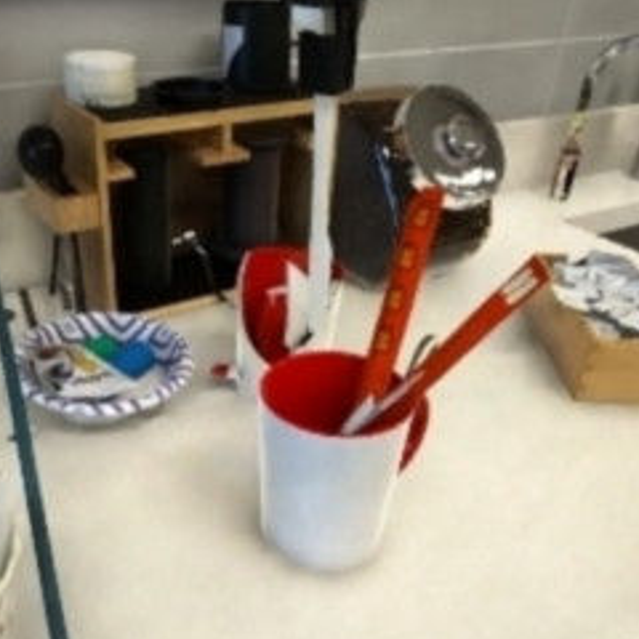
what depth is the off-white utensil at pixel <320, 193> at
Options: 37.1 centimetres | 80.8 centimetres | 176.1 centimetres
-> 37.1 centimetres
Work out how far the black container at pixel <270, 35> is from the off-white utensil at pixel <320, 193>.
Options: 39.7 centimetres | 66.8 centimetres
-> 39.7 centimetres
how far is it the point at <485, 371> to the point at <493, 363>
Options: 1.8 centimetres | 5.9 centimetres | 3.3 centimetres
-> 1.8 centimetres
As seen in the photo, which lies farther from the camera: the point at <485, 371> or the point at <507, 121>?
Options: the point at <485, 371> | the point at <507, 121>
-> the point at <507, 121>
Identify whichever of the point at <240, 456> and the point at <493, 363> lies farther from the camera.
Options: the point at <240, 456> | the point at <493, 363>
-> the point at <493, 363>
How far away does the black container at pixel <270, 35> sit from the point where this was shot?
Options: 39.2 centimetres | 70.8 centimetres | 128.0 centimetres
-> 70.8 centimetres
